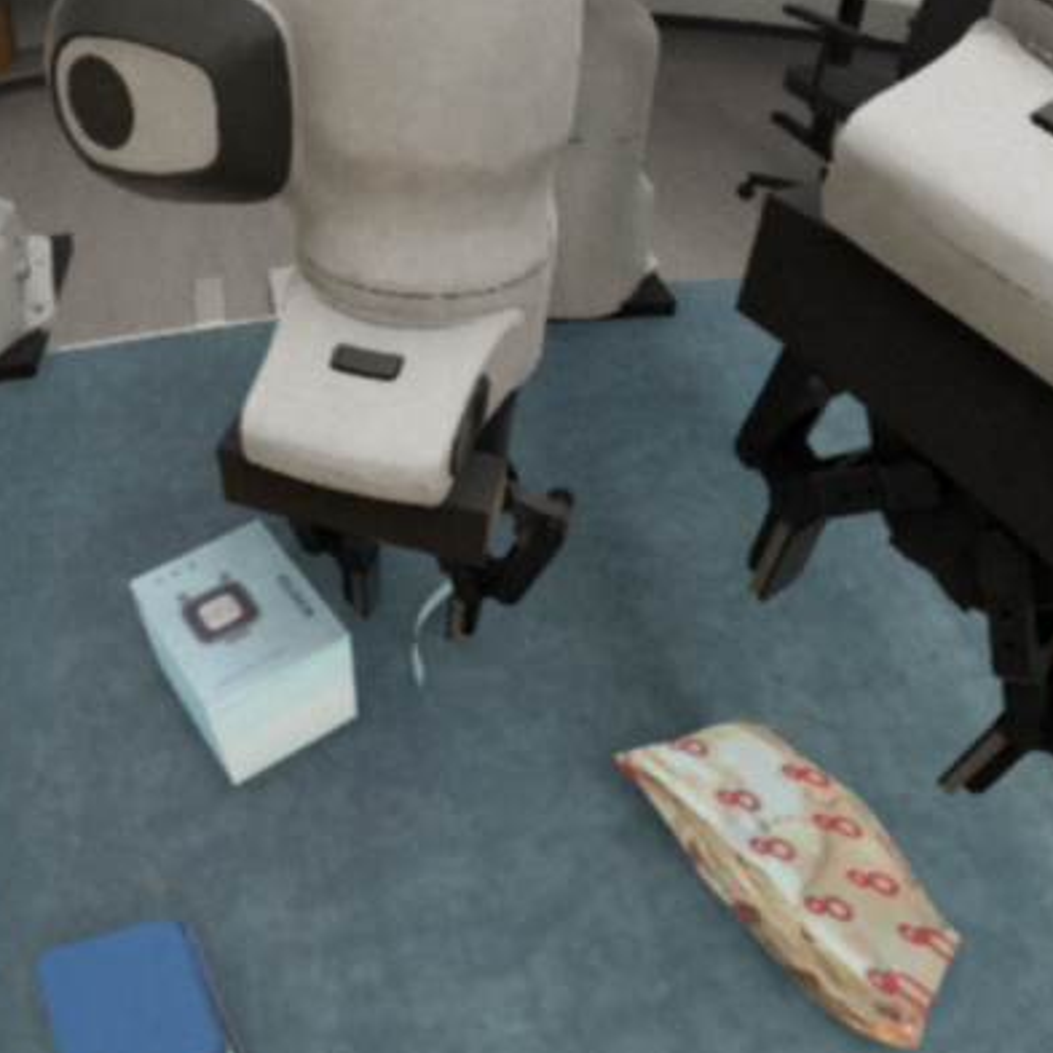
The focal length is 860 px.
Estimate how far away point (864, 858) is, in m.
0.312
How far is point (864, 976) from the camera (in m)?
0.277
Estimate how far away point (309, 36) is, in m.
0.203
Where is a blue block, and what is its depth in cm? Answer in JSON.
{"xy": [167, 1024], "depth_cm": 25.1}
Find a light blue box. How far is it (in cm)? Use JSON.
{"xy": [255, 697], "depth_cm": 34.2}
